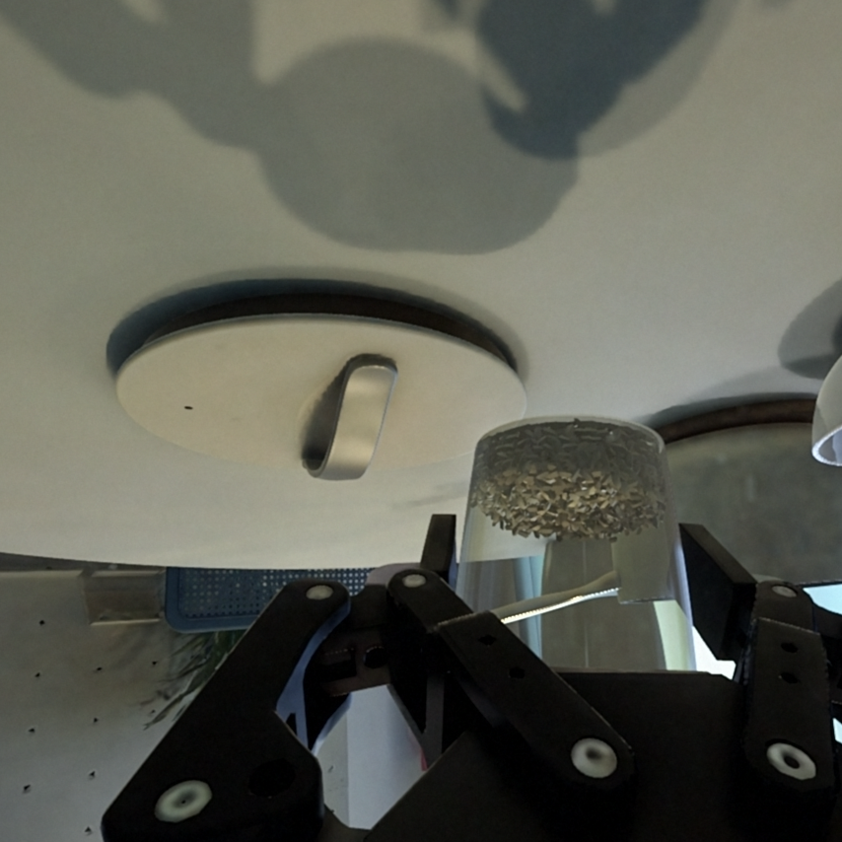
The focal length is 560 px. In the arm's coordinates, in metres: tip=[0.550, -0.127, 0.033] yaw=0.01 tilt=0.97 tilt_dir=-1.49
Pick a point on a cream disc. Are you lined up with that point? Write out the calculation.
Cream disc: at (266, 369)
Where the gripper would land if it went straight down: (559, 520)
Gap right in the picture ≈ -0.107 m
Gap up in the picture ≈ -0.054 m, after correcting for the viewing angle (in raw pixels, the point is above the landing spot)
Picture right, in the arm's axes = (cos(yaw), sin(yaw)) = (cos(0.01), sin(0.01)) = (1.000, 0.010)
Picture up, in the arm's axes = (-sin(yaw), cos(yaw)) = (-0.010, 1.000)
Move = gap right · picture right + gap up · picture up = -0.107 · (1.000, 0.010) + (-0.054) · (-0.010, 1.000) = (-0.106, -0.055) m
Goal = tip + move = (0.550, -0.127) + (-0.106, -0.055) = (0.444, -0.182) m
Length of the move = √((-0.106)² + (-0.055)²) = 0.119 m
Lined up (within 0.02 m)? 0.119 ≥ 0.02, so no
